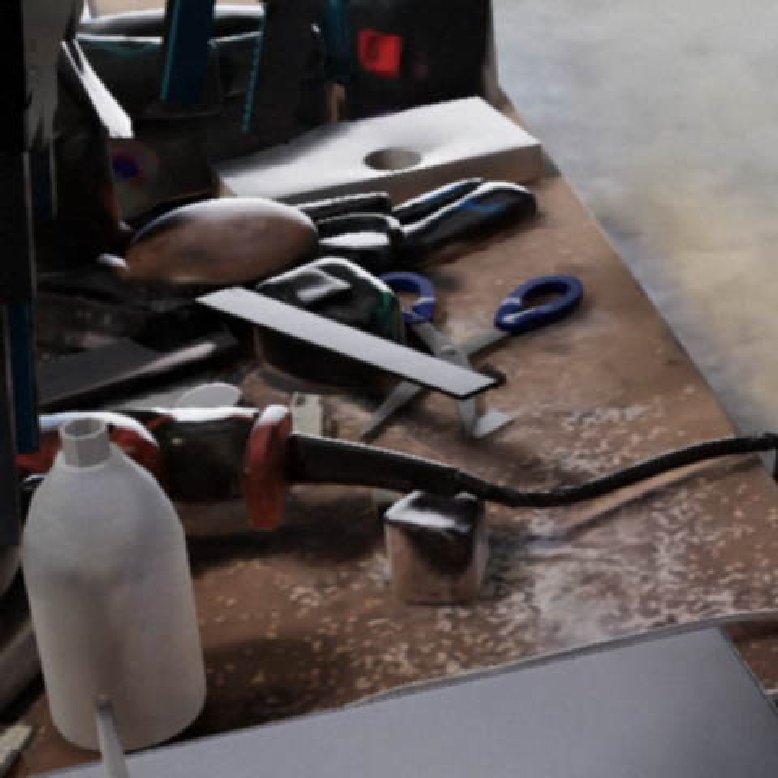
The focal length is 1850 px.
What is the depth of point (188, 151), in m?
0.986
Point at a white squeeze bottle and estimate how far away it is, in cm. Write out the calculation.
Location: (91, 581)
Opposite edges: (81, 418), (136, 748)
Apparent span = sqrt((136 - 81)**2 + (748 - 418)**2) = 335 px
Physical span ~ 10.8 cm
Distance from the camera = focal length * physical span / apparent span = 1850 * 10.8 / 335 = 59.6 cm
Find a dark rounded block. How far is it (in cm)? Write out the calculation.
Location: (425, 527)
Opposite edges: (436, 495), (436, 602)
Apparent span = 602 - 495 = 107 px
Physical span ~ 3.9 cm
Distance from the camera = focal length * physical span / apparent span = 1850 * 3.9 / 107 = 67.4 cm
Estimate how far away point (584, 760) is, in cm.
45.4
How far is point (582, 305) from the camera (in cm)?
87.2
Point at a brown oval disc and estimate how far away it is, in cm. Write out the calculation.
Location: (205, 230)
Opposite edges: (125, 258), (319, 234)
Apparent span = sqrt((319 - 125)**2 + (258 - 234)**2) = 195 px
Physical span ~ 8.8 cm
Distance from the camera = focal length * physical span / apparent span = 1850 * 8.8 / 195 = 83.5 cm
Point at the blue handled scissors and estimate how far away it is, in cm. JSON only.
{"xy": [512, 324], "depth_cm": 83.9}
